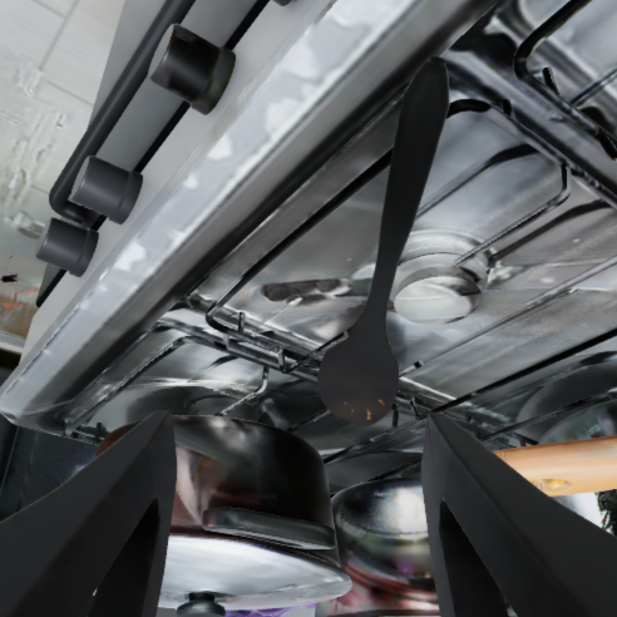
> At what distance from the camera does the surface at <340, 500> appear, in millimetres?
624 mm.
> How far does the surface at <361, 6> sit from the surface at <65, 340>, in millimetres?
roughly 329 mm
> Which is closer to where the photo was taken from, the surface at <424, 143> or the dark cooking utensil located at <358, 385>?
That would be the surface at <424, 143>.
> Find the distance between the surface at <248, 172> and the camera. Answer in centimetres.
The camera is 31.8 cm from the surface at <248, 172>.
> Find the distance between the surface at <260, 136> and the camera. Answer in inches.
Somewhere near 11.9 in.
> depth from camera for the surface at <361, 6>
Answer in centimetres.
About 25.0 cm.
